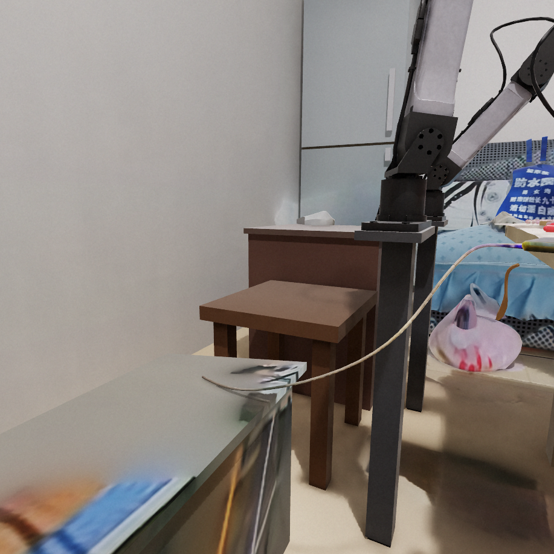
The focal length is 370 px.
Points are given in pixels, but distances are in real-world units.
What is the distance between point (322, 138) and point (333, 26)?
0.534 meters

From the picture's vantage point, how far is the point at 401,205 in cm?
50.8

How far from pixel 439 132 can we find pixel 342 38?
66.86 inches

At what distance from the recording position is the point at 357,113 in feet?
6.147

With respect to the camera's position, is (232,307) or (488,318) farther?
(488,318)

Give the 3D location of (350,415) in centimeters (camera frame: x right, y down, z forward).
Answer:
(18.6, 35.5, 95.4)

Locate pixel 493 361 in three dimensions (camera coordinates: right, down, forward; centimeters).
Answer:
(73.4, 28.7, 126.4)

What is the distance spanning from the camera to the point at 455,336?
4.186ft

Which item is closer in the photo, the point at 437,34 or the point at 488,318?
the point at 437,34

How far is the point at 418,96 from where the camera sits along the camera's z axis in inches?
19.06

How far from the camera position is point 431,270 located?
3.099 feet

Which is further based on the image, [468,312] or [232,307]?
[468,312]

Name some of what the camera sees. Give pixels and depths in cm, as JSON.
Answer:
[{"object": "charging cable", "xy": [499, 244], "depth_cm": 33.6}, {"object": "low stool", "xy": [313, 315], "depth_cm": 71.1}, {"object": "pale pink plastic bag", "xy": [476, 344], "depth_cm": 125.6}]

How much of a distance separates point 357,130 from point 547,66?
1.182 metres

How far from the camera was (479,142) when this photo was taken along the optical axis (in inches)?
33.44

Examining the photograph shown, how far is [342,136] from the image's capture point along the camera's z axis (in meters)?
1.922

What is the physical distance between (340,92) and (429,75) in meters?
1.570

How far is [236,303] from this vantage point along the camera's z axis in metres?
0.797
